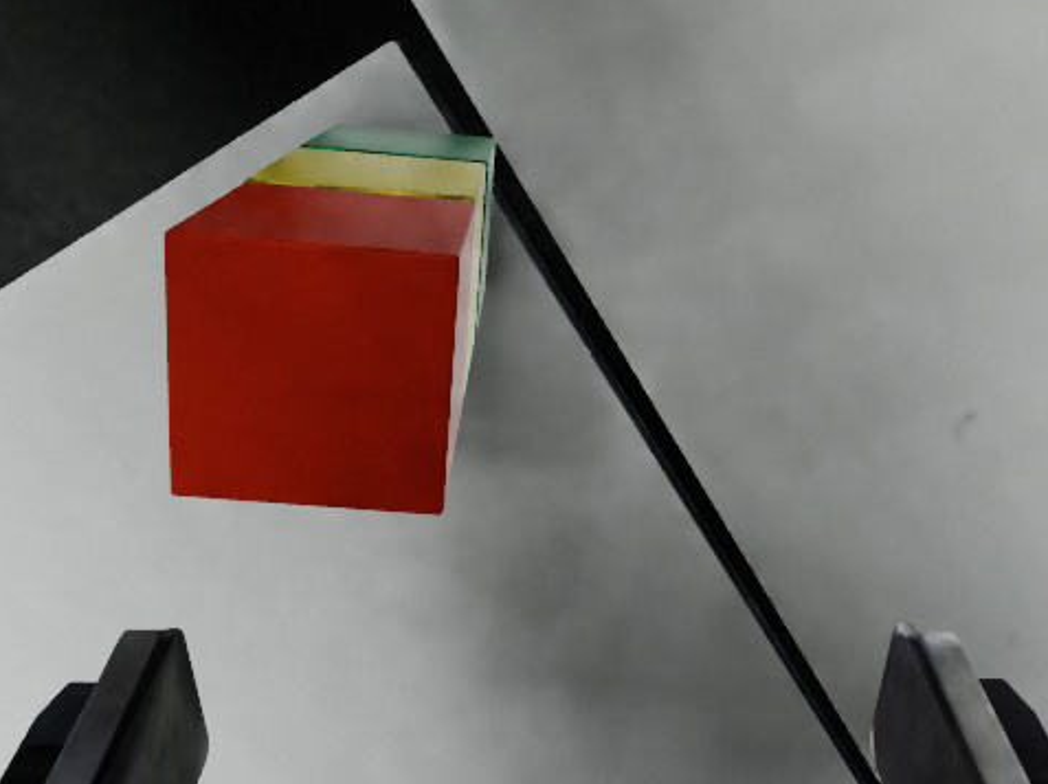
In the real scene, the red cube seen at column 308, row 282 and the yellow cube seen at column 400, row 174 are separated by 0.071 meters, point to point.
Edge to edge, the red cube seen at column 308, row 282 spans 0.052 meters.
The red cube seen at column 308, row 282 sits 0.170 meters from the camera.
